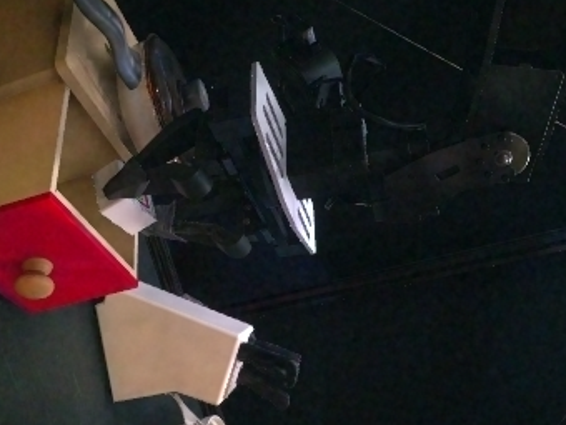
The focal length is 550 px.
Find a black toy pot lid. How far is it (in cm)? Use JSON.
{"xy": [170, 77], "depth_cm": 42.5}
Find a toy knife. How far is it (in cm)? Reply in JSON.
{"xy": [255, 354], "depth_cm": 48.6}
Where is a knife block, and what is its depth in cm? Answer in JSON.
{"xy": [178, 344], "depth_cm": 49.8}
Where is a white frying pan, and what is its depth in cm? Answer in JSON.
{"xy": [127, 77], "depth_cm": 39.2}
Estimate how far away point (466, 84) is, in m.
0.295
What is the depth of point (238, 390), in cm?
76.3
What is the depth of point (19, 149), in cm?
34.3
